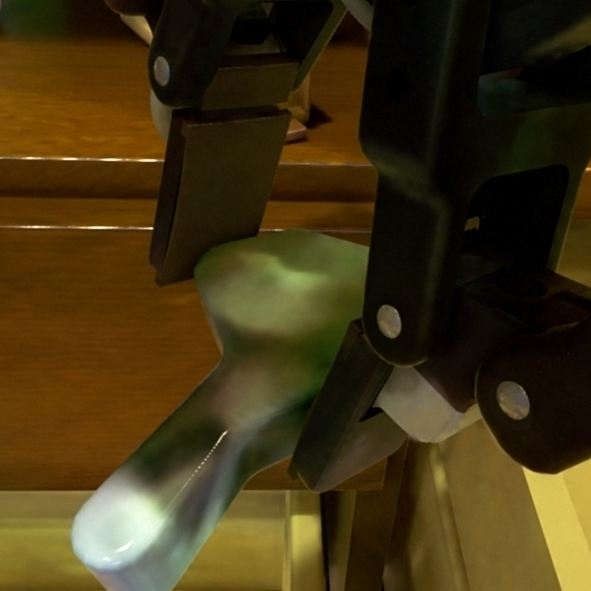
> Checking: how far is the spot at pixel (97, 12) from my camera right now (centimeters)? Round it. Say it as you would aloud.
Thirty-one centimetres.
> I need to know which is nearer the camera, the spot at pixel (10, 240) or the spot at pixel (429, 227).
The spot at pixel (429, 227).
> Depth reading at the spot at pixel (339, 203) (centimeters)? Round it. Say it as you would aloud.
Twenty-three centimetres.
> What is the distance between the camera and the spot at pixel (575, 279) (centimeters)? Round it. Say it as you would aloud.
Thirty-eight centimetres.
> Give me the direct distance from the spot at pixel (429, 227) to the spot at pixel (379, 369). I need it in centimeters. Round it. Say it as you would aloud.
Three centimetres.
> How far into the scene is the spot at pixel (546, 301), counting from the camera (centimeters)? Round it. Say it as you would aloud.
Nine centimetres.
